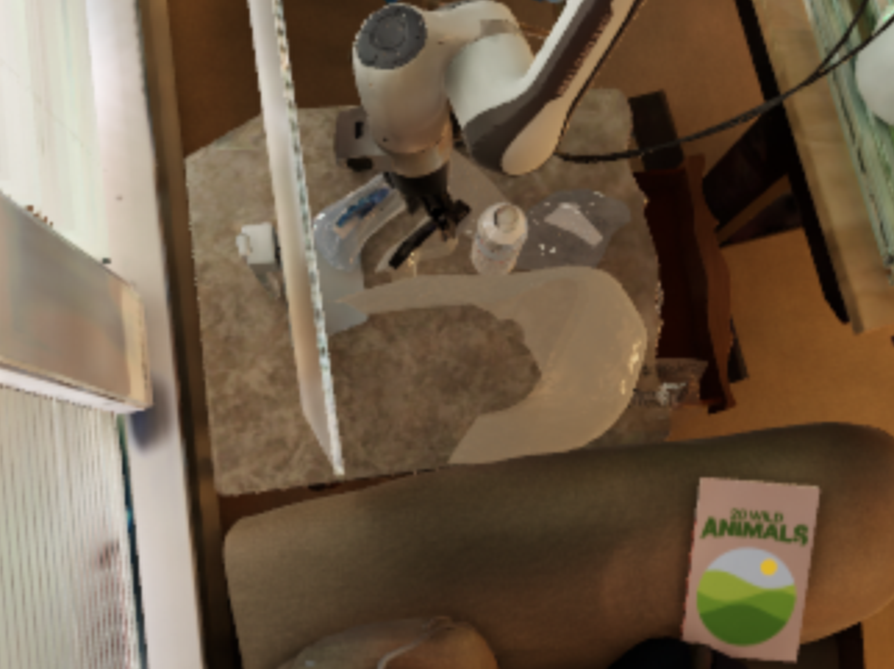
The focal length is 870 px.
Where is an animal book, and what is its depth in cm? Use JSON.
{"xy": [762, 545], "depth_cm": 109.9}
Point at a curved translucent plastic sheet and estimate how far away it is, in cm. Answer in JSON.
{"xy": [576, 398], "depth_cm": 117.7}
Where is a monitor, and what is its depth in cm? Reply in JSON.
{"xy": [304, 292], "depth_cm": 89.3}
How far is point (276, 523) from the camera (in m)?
1.09
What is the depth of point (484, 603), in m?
1.07
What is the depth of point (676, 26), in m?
1.90
